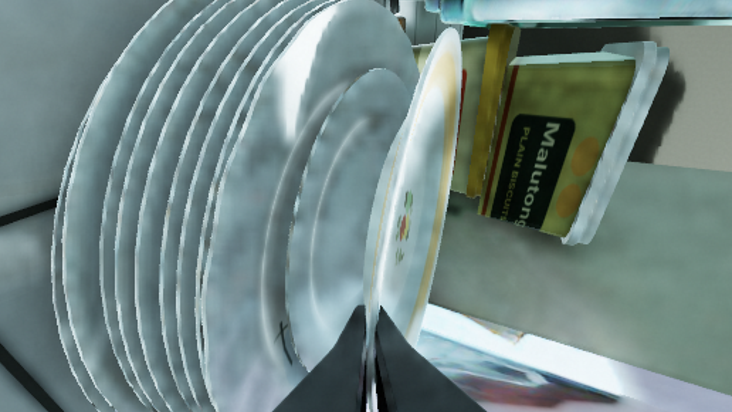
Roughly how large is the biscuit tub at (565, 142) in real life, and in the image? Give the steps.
Actual size ≈ 19.1 cm
Edge pixels: (528, 228), (575, 54)
Apparent size = sqrt((575 - 528)^2 + (228 - 54)^2) = 180 px
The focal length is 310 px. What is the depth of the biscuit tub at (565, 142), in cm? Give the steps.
Distance = focal length * actual size / apparent size = 310 * 19.1 / 180 = 32.9 cm
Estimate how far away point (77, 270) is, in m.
0.083
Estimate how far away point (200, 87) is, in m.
0.090
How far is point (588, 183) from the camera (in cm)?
32.2
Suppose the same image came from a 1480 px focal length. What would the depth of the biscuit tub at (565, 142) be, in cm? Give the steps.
Distance = focal length * actual size / apparent size = 1480 * 19.1 / 180 = 157.0 cm
